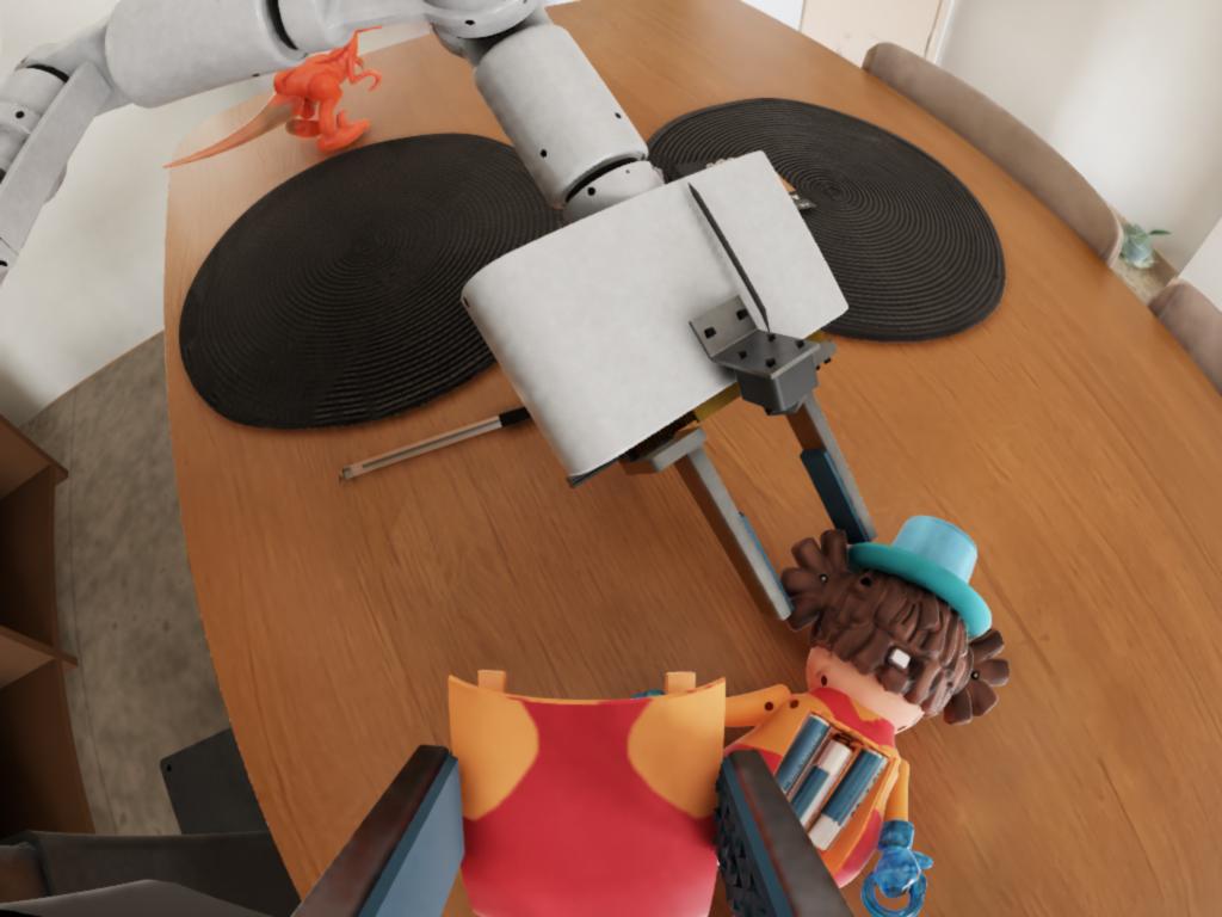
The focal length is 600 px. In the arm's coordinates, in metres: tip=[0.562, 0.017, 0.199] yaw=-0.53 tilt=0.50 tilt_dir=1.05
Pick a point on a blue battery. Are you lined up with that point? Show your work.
Blue battery: pixel (804, 807)
Where the gripper would land: (605, 779)
Gap right in the image ≈ 0.084 m
Gap up in the image ≈ -0.015 m
Image right, in the arm's axes = (cos(yaw), sin(yaw)) = (cos(-0.53), sin(-0.53)) = (0.863, -0.506)
Image up, in the arm's axes = (-sin(yaw), cos(yaw)) = (0.506, 0.863)
Move = gap right * image right + gap up * image up = 0.084 * (0.863, -0.506) + (-0.015) * (0.506, 0.863) = (0.065, -0.055) m
Target = tip + move = (0.562, 0.017) + (0.065, -0.055) = (0.627, -0.038) m
Length of the move = sqrt(0.065^2 + (-0.055)^2) = 0.085 m
Lined up (within 0.02 m)? 0.085 >= 0.02, so no
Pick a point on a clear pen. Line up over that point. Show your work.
Clear pen: pixel (444, 438)
Where the gripper would land: (605, 779)
Gap right in the image ≈ -0.107 m
Gap up in the image ≈ 0.208 m
Image right, in the arm's axes = (cos(yaw), sin(yaw)) = (cos(-0.53), sin(-0.53)) = (0.863, -0.506)
Image up, in the arm's axes = (-sin(yaw), cos(yaw)) = (0.506, 0.863)
Move = gap right * image right + gap up * image up = -0.107 * (0.863, -0.506) + 0.208 * (0.506, 0.863) = (0.013, 0.234) m
Target = tip + move = (0.562, 0.017) + (0.013, 0.234) = (0.575, 0.251) m
Length of the move = sqrt(0.013^2 + 0.234^2) = 0.234 m
Lined up before the move (within 0.02 m)? 0.234 >= 0.02, so no
